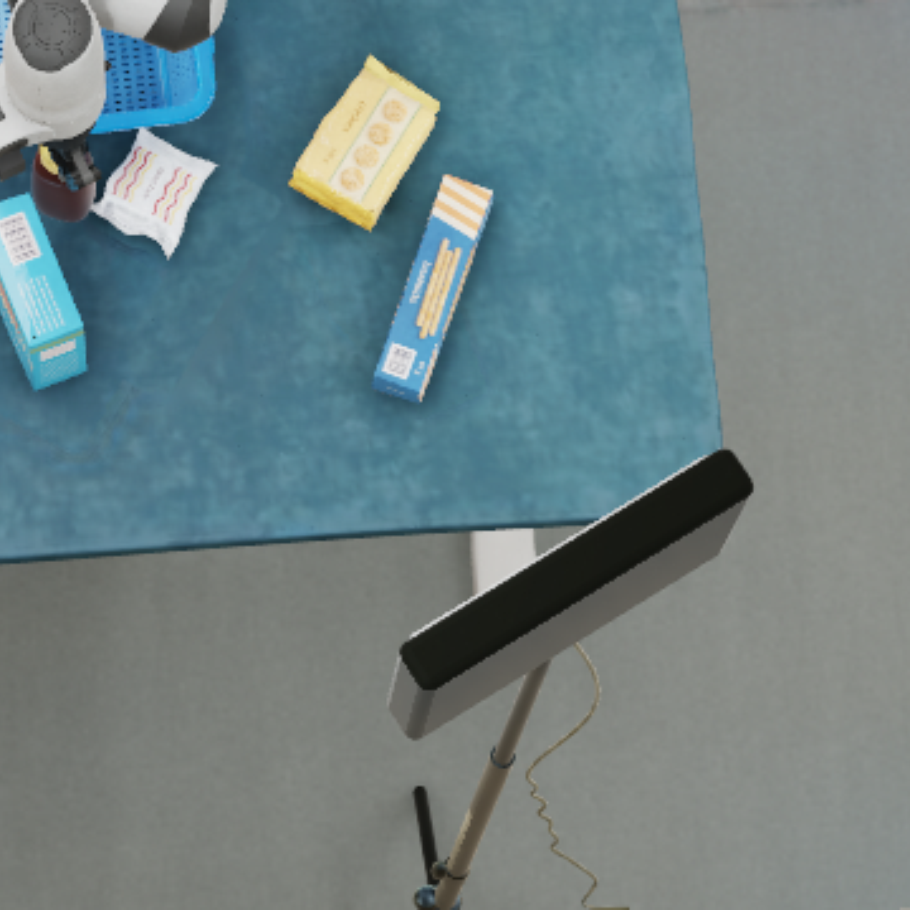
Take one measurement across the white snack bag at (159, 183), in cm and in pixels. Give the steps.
Actual span ~ 9.6 cm
Edge pixels: (128, 235), (179, 151)
Span in pixels = sqrt((179 - 128)**2 + (235 - 151)**2) = 98 px
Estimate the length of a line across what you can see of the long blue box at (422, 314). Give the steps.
Actual span ~ 22.0 cm
Edge pixels: (394, 396), (469, 185)
Span in pixels = sqrt((469 - 394)**2 + (396 - 185)**2) = 224 px
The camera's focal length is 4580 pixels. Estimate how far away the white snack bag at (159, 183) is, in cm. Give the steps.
Distance from the camera = focal length * actual span / span in pixels = 4580 * 9.6 / 98 = 448.7 cm
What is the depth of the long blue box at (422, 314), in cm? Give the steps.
Distance from the camera = focal length * actual span / span in pixels = 4580 * 22.0 / 224 = 449.8 cm
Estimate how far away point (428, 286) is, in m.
4.402
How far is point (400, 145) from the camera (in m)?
4.428
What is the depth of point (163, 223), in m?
4.420
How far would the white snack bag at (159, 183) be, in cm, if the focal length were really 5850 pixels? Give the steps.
Distance from the camera = focal length * actual span / span in pixels = 5850 * 9.6 / 98 = 573.1 cm
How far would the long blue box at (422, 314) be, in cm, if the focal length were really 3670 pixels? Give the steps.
Distance from the camera = focal length * actual span / span in pixels = 3670 * 22.0 / 224 = 360.4 cm
